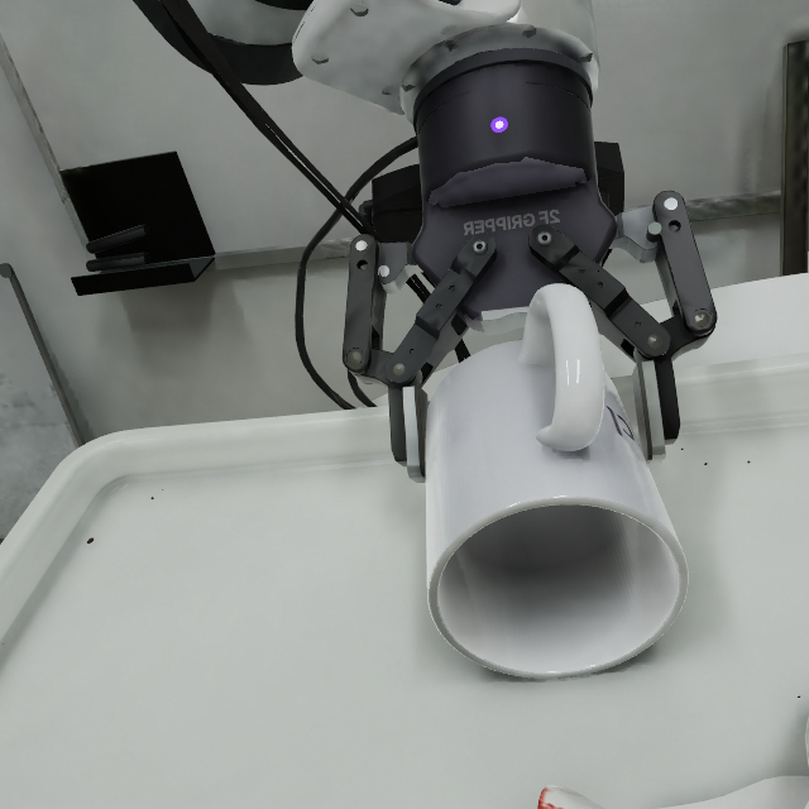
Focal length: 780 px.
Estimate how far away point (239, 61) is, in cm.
38.7
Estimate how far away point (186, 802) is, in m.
0.261
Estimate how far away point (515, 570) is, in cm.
30.8
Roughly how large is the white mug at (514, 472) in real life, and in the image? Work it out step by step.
Physical span ~ 12.2 cm
Edge pixels: (471, 356), (591, 673)
Span in pixels = sqrt((591 - 471)**2 + (673 - 356)**2) = 339 px
